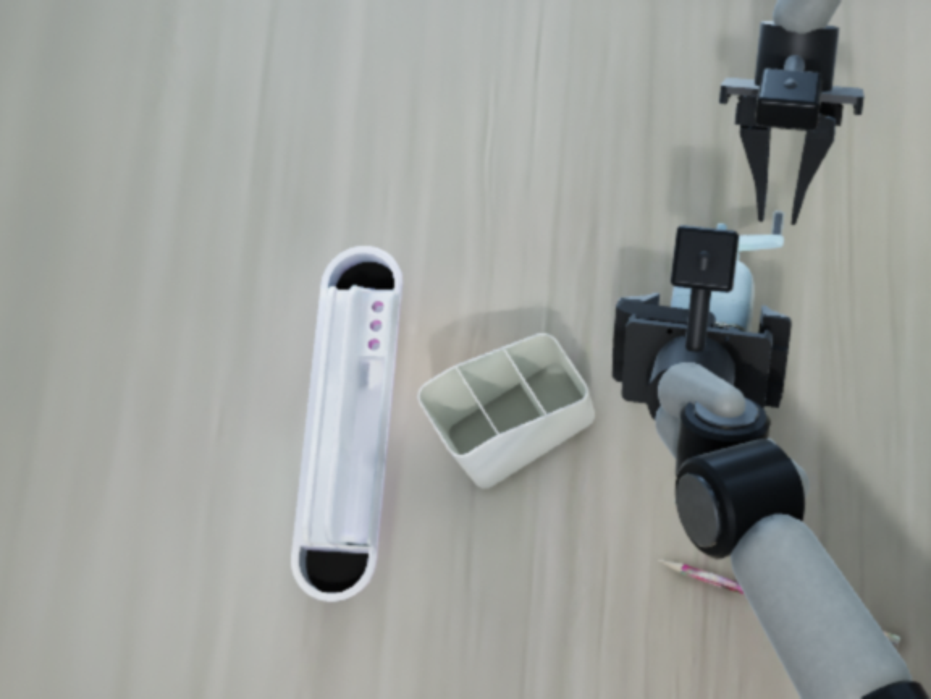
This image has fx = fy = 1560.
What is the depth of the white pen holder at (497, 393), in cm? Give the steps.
Actual size ≈ 11.8 cm
Opposite edges: (444, 443), (571, 363)
Size in the image = √((571 - 444)² + (443 - 363)²) = 150 px
Depth = focal length · actual size / size in the image = 1560 · 11.8 / 150 = 122.7 cm
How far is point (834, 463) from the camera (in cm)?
119.8
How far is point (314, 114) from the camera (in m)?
1.36
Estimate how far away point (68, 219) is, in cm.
137.6
